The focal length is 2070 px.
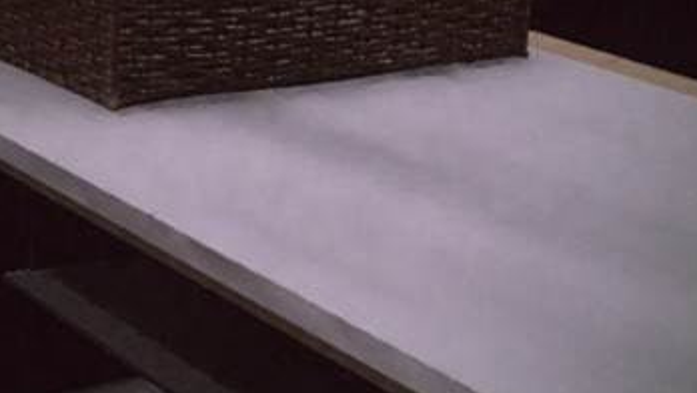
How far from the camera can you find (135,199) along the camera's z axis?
1.23 metres

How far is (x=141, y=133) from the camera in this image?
1376 millimetres

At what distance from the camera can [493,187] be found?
1.28 metres

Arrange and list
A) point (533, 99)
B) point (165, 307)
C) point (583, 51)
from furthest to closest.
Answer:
1. point (583, 51)
2. point (533, 99)
3. point (165, 307)

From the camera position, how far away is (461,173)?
4.302 ft

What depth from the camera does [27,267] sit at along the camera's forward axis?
254.2 cm

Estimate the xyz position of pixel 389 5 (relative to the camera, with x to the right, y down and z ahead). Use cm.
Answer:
(3.0, -14.2, 153.3)

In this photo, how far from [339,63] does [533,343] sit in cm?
53.5

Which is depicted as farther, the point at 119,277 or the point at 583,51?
the point at 583,51

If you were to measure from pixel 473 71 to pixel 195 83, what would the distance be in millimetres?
243

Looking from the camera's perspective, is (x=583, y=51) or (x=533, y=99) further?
(x=583, y=51)

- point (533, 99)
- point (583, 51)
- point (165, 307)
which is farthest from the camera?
point (583, 51)

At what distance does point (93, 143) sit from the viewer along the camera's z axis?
4.422 feet

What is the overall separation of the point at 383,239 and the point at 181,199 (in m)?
0.14

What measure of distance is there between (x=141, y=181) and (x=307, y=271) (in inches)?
7.56

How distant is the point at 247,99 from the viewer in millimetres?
1477

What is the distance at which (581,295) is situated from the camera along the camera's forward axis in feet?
3.59

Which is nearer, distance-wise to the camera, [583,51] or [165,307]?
[165,307]

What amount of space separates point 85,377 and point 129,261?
1250mm

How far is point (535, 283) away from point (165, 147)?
33.1 centimetres

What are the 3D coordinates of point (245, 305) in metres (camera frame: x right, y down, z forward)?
(-0.057, 0.061, 1.151)

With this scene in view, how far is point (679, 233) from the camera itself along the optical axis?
120.6 cm

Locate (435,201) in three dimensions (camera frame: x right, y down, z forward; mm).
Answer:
(52, 3, 1250)
